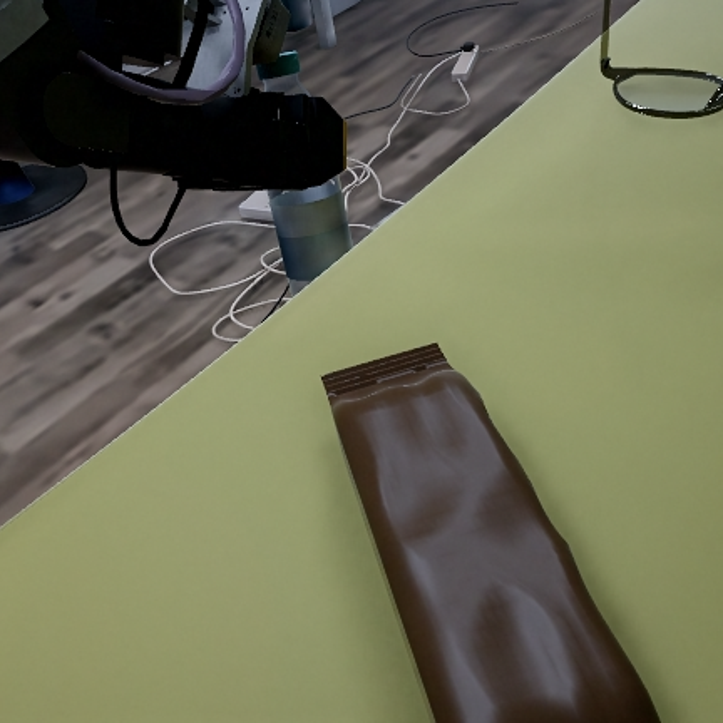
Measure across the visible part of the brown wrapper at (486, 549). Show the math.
True span ≈ 4.2 cm
Edge pixels: (385, 583), (555, 527)
Span in the image = √((555 − 385)² + (583 − 527)²) = 179 px
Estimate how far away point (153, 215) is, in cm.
213.3
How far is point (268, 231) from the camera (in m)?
1.948
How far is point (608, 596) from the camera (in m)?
0.197
